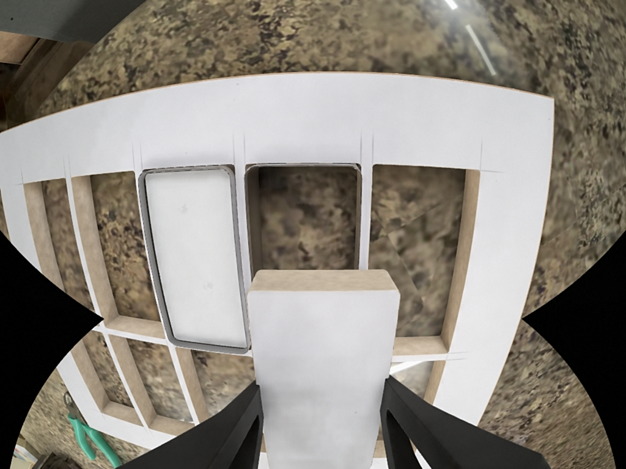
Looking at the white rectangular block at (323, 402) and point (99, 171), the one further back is point (99, 171).
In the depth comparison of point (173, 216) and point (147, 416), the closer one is point (173, 216).
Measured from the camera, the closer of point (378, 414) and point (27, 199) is point (378, 414).
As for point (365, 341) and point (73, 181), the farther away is point (73, 181).
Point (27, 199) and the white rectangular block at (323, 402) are 23.0 centimetres apart.
